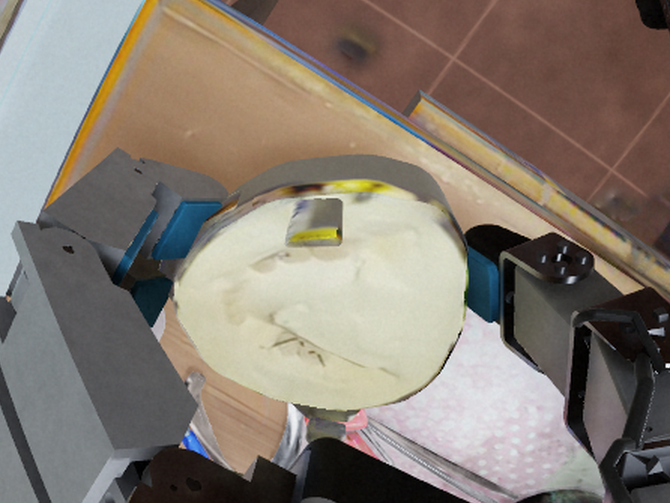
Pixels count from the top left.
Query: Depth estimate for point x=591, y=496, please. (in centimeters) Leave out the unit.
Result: 38.3
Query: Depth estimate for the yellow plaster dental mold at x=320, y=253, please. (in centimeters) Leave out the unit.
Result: 21.6
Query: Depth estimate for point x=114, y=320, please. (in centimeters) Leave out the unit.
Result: 13.3
